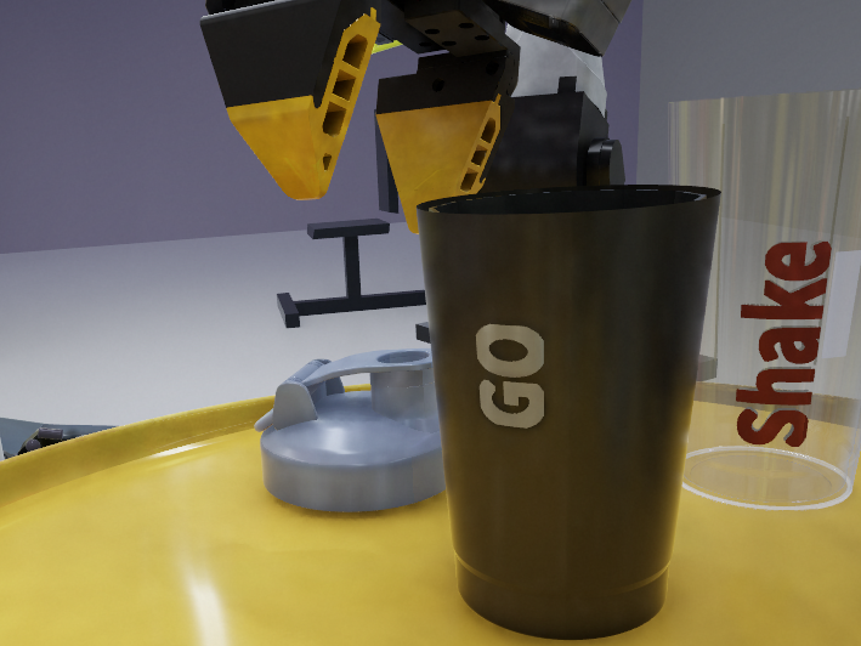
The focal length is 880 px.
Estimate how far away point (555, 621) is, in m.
0.27
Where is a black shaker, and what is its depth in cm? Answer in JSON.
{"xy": [589, 515], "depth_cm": 25.5}
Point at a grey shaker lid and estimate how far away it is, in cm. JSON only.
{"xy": [351, 443], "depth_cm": 37.8}
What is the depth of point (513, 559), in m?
0.27
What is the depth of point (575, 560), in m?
0.26
